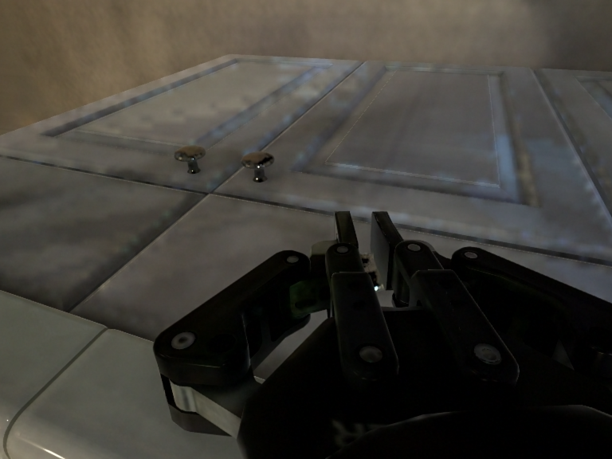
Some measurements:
1. From the viewpoint of this shot, is pixel <547, 300> under 6 cm away? Yes or no?
no
2. Camera-to-pixel <312, 416> range? Answer in cm.
7.3
3. Distance from pixel <366, 427> to pixel <400, 386>? Answer in cm.
1.3
